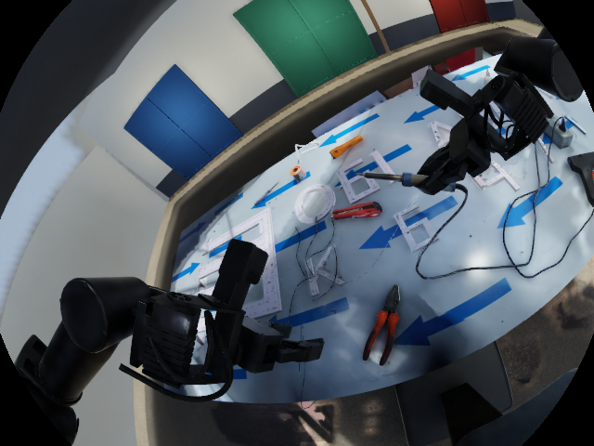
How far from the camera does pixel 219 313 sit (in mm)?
236

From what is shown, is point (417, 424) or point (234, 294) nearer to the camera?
point (234, 294)

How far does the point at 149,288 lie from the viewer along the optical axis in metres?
0.239

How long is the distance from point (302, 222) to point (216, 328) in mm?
475

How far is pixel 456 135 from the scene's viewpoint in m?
0.265

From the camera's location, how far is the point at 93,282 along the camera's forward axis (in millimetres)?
137

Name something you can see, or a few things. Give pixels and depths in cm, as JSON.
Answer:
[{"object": "red utility knife", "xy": [357, 209], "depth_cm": 56.3}, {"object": "orange flashlight", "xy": [333, 152], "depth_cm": 70.8}, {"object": "blue soldering iron", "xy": [416, 179], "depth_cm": 38.6}]

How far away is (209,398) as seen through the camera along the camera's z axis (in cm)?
16.6

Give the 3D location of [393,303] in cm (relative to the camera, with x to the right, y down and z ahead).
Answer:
(19.5, 16.3, 39.3)

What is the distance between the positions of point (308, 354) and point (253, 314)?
33.2 cm

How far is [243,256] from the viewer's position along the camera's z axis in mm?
234

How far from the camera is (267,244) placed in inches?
26.79

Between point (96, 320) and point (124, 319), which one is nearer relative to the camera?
point (96, 320)

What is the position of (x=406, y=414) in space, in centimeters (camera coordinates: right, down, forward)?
(53.5, 94.0, 67.8)

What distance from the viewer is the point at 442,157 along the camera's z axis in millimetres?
327

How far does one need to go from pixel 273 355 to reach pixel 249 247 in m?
0.140

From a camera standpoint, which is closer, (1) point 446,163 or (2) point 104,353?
(2) point 104,353

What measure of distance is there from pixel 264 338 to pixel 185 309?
0.324ft
